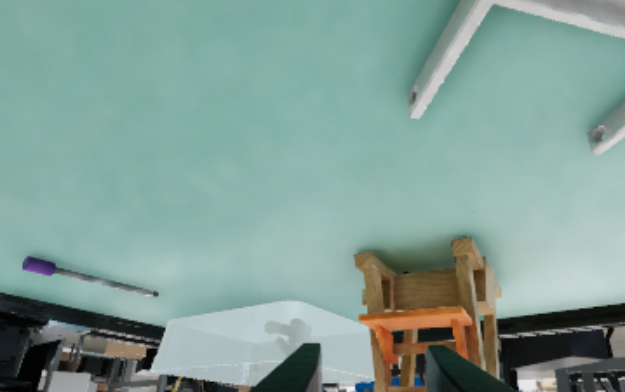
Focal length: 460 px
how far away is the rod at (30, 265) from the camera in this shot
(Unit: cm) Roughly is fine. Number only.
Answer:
41
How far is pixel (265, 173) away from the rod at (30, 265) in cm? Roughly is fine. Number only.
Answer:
27
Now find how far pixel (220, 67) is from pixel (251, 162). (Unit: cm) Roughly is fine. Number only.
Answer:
7
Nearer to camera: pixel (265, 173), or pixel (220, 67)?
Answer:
pixel (220, 67)
